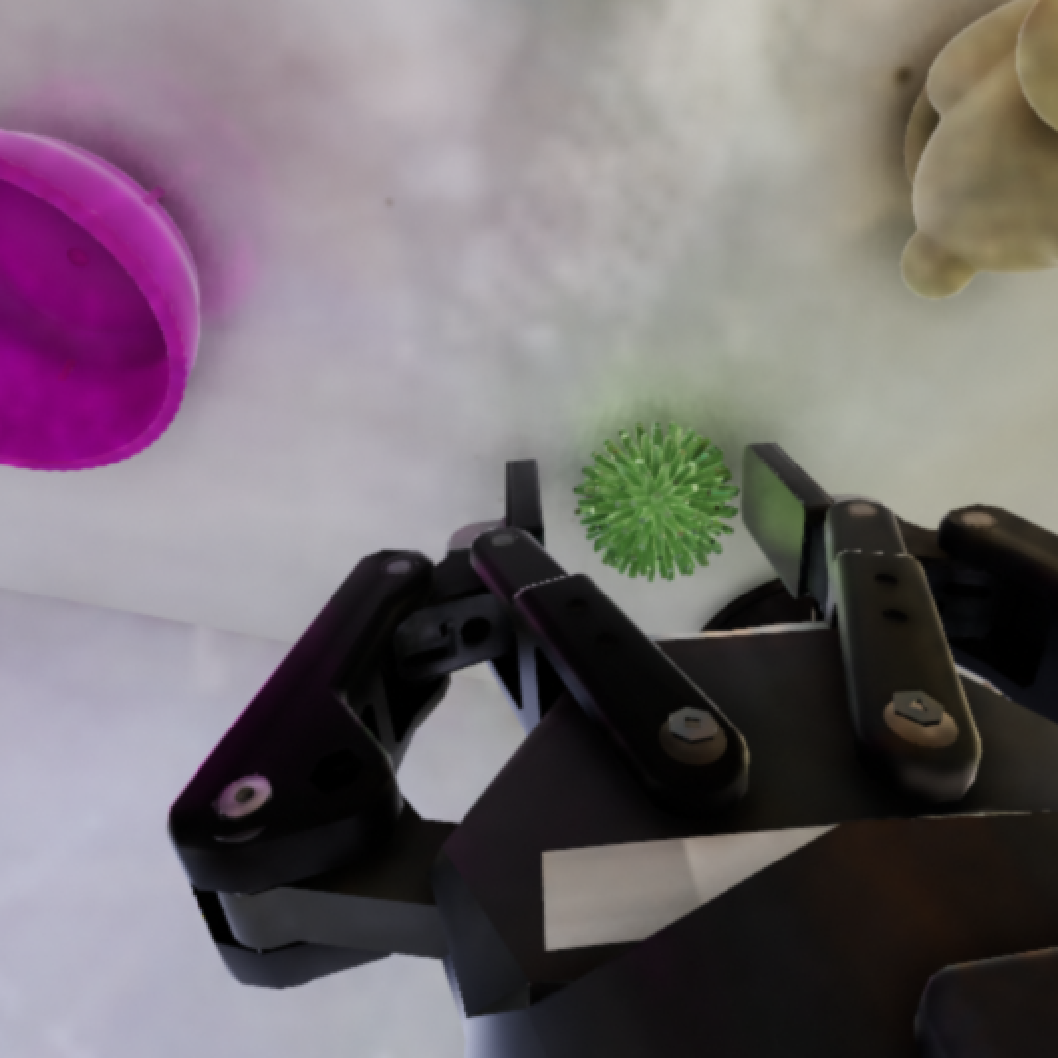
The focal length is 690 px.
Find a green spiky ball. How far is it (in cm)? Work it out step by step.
Position in the image: (671, 521)
Opposite edges: (624, 428), (690, 575)
Span in pixels = √((690 − 624)² + (575 − 428)²) = 161 px
Actual span ≈ 3.9 cm
Distance from the camera = focal length × actual span ÷ span in pixels = 690 × 3.9 ÷ 161 = 16.7 cm
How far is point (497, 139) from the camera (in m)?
0.134
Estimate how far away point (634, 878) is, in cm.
6.5
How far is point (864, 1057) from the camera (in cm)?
3.3
